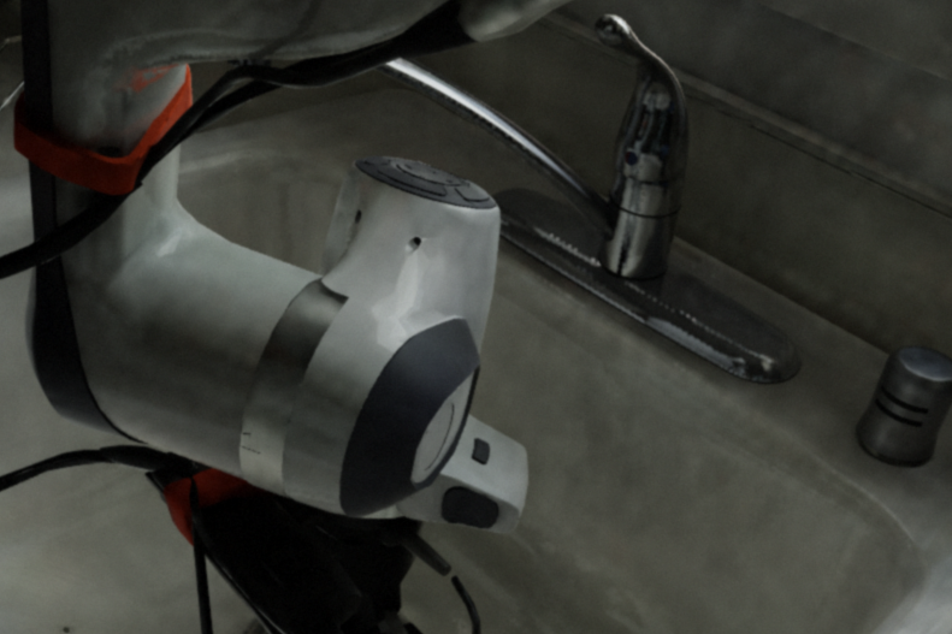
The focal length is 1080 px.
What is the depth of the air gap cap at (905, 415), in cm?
58.8
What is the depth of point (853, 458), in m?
0.60
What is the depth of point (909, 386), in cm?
56.9
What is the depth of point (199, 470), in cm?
54.9
